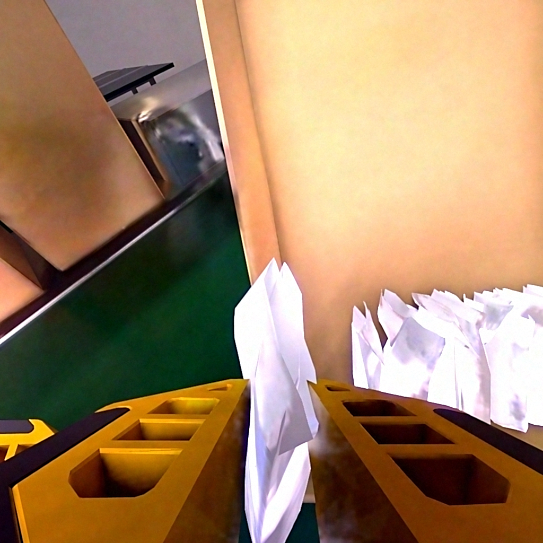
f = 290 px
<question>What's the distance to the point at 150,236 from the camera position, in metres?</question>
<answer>About 0.595 m</answer>
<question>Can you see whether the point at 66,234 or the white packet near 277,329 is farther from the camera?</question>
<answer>The point at 66,234</answer>
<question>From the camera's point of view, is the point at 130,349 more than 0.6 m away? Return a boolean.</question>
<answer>False</answer>
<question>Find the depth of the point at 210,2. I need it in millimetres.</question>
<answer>About 171 mm</answer>
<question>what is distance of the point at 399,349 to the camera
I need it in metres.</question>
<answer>About 0.237 m</answer>
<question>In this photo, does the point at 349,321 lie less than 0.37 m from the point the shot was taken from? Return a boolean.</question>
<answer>True</answer>
